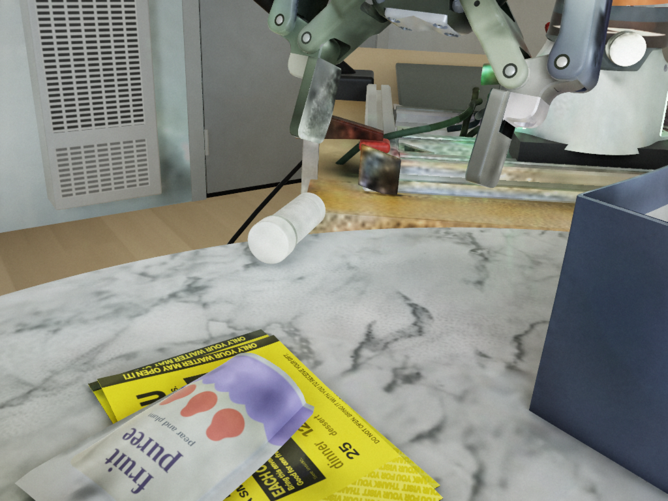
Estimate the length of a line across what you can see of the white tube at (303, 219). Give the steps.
True span: about 2.8 cm
Edges: (290, 202), (312, 230)
Span in the image = sqrt((312 - 290)^2 + (230 - 202)^2) = 36 px
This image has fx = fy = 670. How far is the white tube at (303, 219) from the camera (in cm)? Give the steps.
Depth = focal length * true span / span in the image = 670 * 2.8 / 36 = 52.1 cm
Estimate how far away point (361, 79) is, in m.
1.105
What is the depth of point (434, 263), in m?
0.501
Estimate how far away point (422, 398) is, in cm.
34.9
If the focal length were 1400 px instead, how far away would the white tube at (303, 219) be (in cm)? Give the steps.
Depth = focal length * true span / span in the image = 1400 * 2.8 / 36 = 108.9 cm
